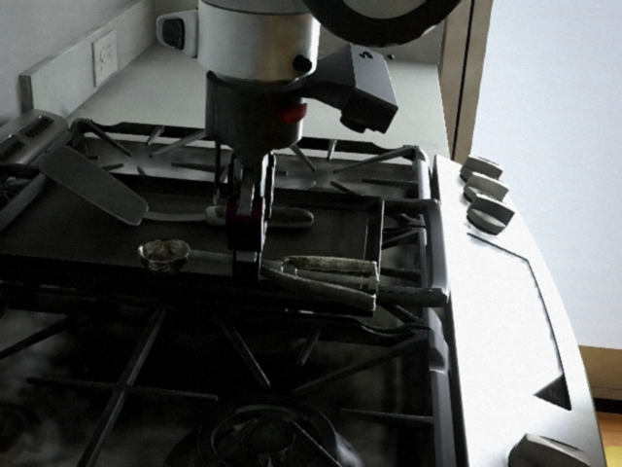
Question: Any idea how far the range knob at (501, 214) is from the metal scoop at (271, 269) in inches? Leave out the unit.
Answer: 17

Question: which is deeper the range knob at (501, 214) or the spatula at (80, 183)
Answer: range knob

Question: Estimate how far from the lens pixel (61, 14) is. Use inches. Leave out the unit.
Answer: 53

Question: Depth estimate for pixel (1, 70), please. Use inches. Leave out the unit.
Answer: 46

Question: How far apart, point to point, are the spatula at (80, 183) and pixel (21, 207) in inches? Leave out the unit.
Answer: 3

